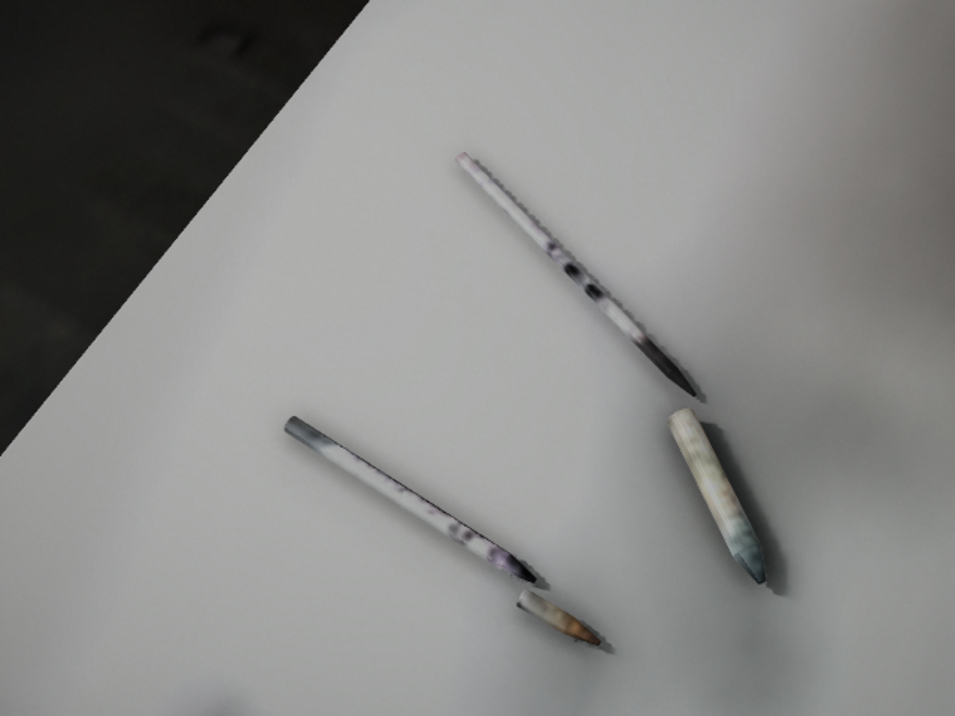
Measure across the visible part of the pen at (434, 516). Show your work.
True span ≈ 12.3 cm
Endpoints: (286, 421), (535, 581)
Apparent span = √((535 - 286)² + (581 - 421)²) = 296 px
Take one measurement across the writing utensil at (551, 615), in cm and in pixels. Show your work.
True span ≈ 3.6 cm
Endpoints: (519, 596), (599, 644)
Apparent span = √((599 - 519)² + (644 - 596)²) = 93 px
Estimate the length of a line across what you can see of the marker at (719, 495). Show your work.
True span ≈ 7.7 cm
Endpoints: (677, 411), (763, 583)
Apparent span = √((763 - 677)² + (583 - 411)²) = 192 px
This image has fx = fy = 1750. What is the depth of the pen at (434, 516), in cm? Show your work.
Distance from the camera = focal length · true span / apparent span = 1750 · 12.3 / 296 = 72.7 cm
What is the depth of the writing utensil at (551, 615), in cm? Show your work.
Distance from the camera = focal length · true span / apparent span = 1750 · 3.6 / 93 = 67.7 cm
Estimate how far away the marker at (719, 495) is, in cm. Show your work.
Distance from the camera = focal length · true span / apparent span = 1750 · 7.7 / 192 = 70.2 cm
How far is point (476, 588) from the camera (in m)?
0.692
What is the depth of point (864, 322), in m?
0.737
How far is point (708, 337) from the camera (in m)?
0.737
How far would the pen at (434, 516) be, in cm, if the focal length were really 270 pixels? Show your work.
Distance from the camera = focal length · true span / apparent span = 270 · 12.3 / 296 = 11.2 cm
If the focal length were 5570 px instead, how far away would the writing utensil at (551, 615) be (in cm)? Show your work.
Distance from the camera = focal length · true span / apparent span = 5570 · 3.6 / 93 = 215.6 cm
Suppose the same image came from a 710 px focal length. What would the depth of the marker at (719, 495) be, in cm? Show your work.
Distance from the camera = focal length · true span / apparent span = 710 · 7.7 / 192 = 28.5 cm
